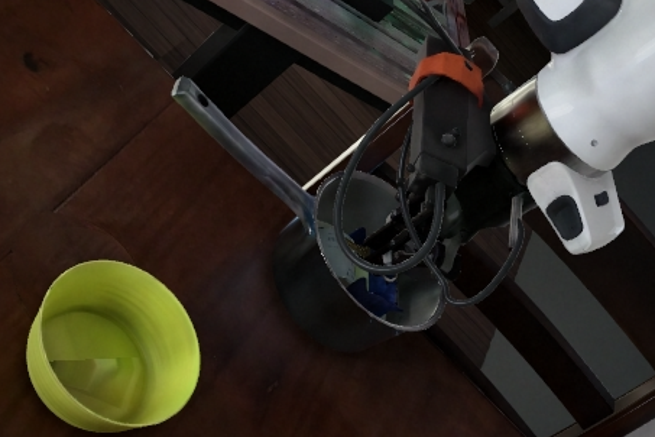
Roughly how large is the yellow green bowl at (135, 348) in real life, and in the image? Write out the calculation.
Real size ≈ 11.9 cm
Opposite edges: (112, 260), (112, 432)
Size in pixels = 432 − 260 = 172 px
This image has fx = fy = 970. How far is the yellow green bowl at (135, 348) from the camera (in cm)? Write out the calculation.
Distance = focal length × real size ÷ size in pixels = 970 × 11.9 ÷ 172 = 67.1 cm
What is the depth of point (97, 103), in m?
0.805
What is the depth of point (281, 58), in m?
1.081
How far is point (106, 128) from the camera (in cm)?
79.7
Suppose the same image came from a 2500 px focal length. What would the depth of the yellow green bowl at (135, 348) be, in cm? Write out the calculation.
Distance = focal length × real size ÷ size in pixels = 2500 × 11.9 ÷ 172 = 173.0 cm
